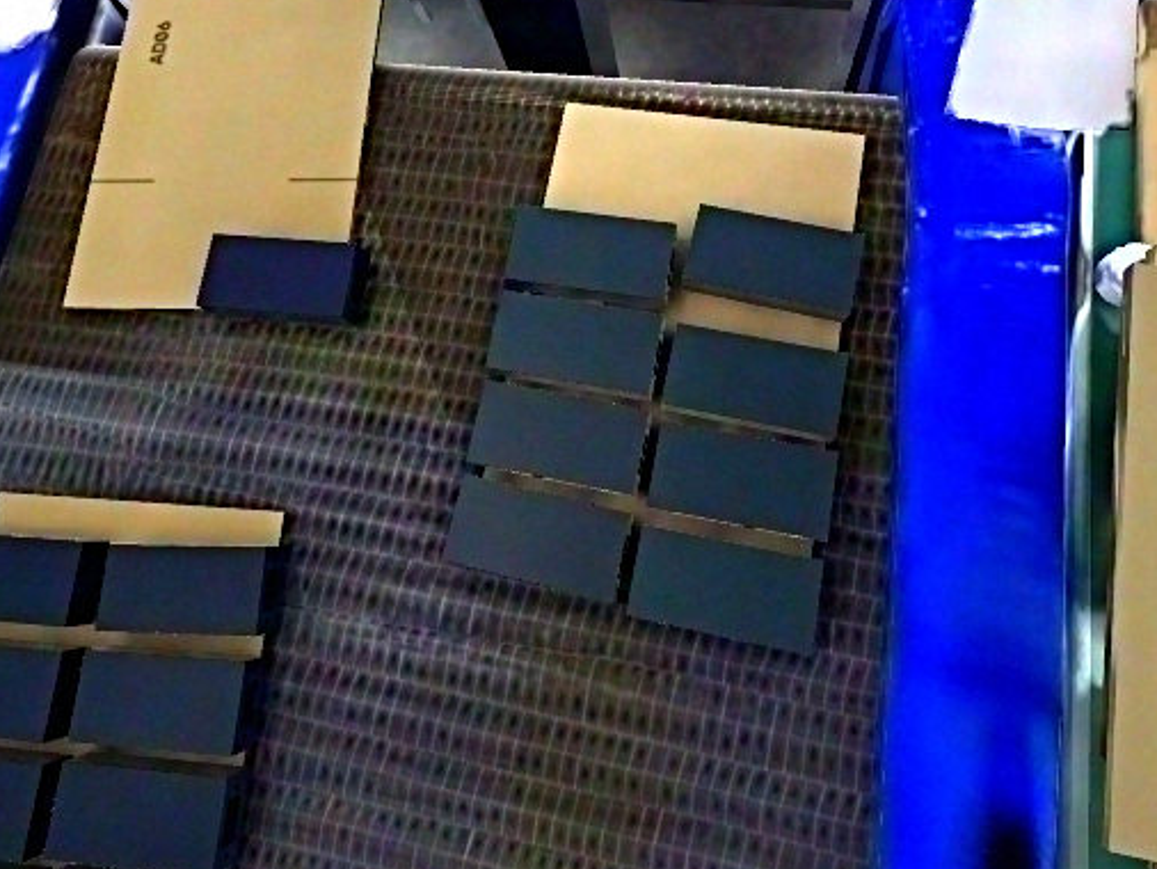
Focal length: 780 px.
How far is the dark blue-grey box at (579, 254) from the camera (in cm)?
74.7
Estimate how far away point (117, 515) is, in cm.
76.0
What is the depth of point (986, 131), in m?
0.747
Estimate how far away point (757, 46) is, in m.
1.738
